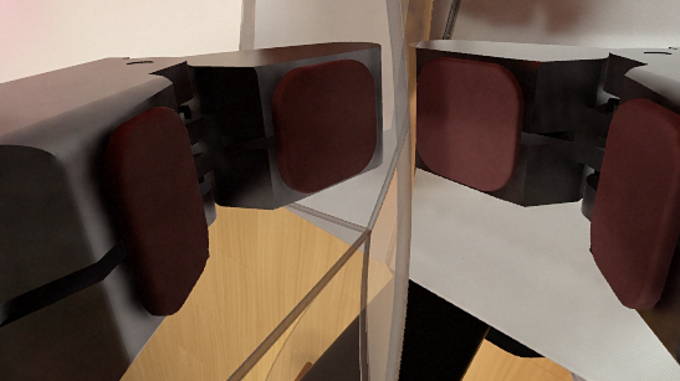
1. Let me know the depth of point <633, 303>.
~63 mm
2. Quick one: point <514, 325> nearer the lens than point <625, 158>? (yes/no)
No
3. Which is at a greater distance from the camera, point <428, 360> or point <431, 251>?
Point <428, 360>
